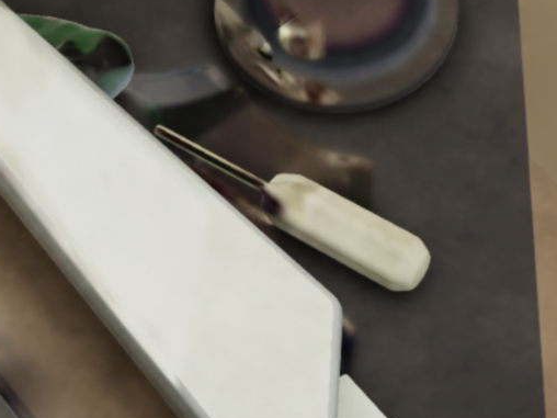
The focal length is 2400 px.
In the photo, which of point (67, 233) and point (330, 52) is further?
point (330, 52)

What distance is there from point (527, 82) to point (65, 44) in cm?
95.2

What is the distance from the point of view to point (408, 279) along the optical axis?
1.06 metres

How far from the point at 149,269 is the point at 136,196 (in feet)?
0.12

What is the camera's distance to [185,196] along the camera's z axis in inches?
40.72

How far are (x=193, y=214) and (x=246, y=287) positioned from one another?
42 millimetres

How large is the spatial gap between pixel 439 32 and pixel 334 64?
5.5cm

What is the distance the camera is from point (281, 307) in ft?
3.31

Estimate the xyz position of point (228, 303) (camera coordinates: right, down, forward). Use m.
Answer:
(-0.021, 0.040, 1.009)

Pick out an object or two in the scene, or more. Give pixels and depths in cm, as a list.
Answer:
- dark shiny disc [298,21]: 112.4 cm
- cream screwdriver [342,243]: 106.6 cm

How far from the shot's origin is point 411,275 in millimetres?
1060

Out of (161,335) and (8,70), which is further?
(8,70)

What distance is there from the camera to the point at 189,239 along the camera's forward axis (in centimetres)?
102.4

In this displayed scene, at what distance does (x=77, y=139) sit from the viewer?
104.7 centimetres

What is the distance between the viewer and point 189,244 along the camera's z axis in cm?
102.3

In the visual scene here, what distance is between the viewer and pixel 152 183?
40.84 inches

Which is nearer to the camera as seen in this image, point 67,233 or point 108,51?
point 67,233

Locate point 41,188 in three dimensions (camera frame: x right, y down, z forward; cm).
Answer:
(-10.2, -0.9, 103.4)
